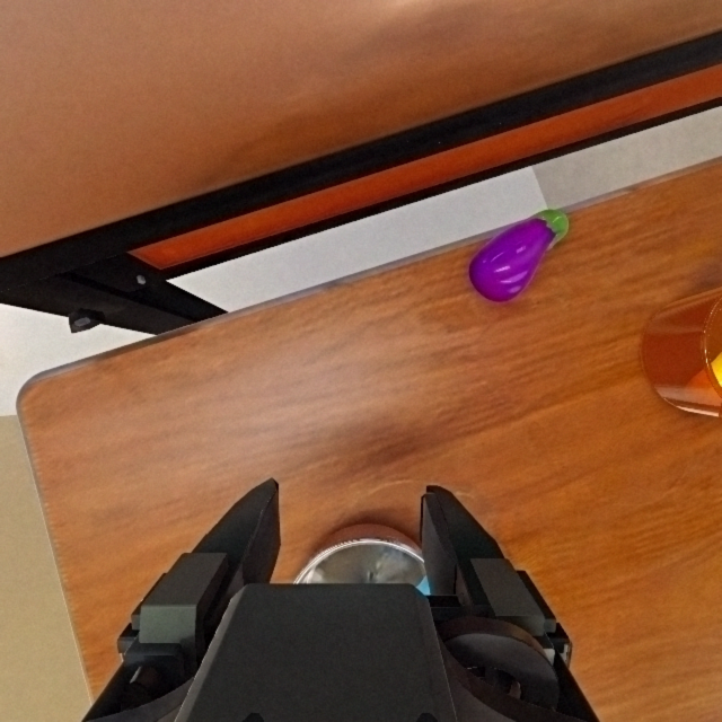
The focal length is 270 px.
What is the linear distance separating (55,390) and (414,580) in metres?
0.269

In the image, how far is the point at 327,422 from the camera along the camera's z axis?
0.183 meters

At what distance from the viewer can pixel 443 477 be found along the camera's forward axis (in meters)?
0.182

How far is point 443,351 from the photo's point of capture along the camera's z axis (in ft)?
0.612

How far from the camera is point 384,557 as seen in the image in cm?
17.7

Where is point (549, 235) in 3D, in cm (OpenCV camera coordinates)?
(12.4, -8.3, 17.8)

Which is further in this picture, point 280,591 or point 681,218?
point 681,218

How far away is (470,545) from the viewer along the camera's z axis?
72 mm

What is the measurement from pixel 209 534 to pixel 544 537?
207 millimetres

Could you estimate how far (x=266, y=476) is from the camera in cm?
18.0

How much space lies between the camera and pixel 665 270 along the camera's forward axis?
0.192 meters

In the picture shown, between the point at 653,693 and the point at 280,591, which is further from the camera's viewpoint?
the point at 653,693

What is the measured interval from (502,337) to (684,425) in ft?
0.453

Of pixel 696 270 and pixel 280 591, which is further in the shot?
pixel 696 270

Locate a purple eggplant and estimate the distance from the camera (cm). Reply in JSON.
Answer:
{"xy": [512, 252], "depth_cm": 16.8}

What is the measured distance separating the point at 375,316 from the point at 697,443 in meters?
0.238

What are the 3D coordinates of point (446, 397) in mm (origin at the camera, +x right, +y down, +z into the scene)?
(58, 25, 185)

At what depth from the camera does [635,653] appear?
0.177m
